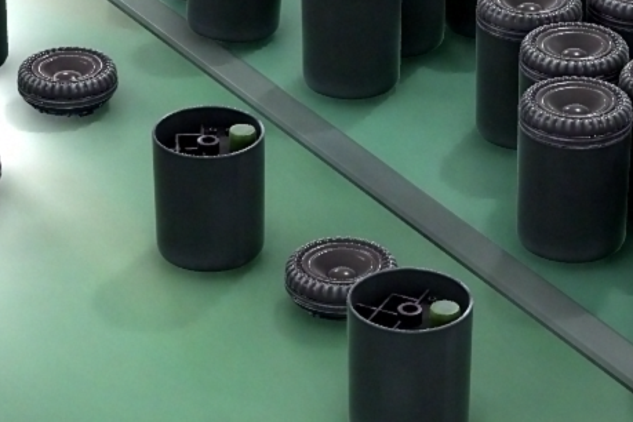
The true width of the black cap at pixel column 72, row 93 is 0.2 feet.
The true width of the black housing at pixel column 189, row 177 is 0.2 feet.
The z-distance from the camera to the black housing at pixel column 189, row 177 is 5.2 feet.
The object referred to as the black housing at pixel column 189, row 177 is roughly 0.3 feet long.
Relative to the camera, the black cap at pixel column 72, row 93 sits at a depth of 5.8 feet.
